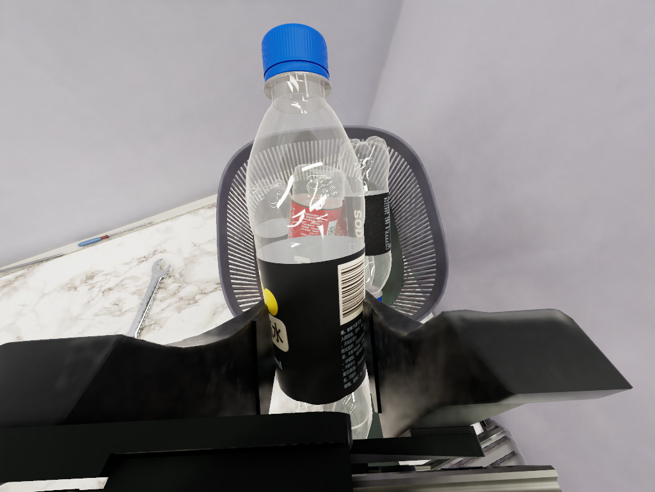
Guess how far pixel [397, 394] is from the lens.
About 73mm
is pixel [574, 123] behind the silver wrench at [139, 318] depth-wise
No
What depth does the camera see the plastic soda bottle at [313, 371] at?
About 109mm
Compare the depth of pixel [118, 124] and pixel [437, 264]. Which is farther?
Pixel [118, 124]
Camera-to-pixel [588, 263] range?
About 220mm
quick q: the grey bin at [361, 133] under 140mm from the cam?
No
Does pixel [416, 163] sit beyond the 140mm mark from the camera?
Yes
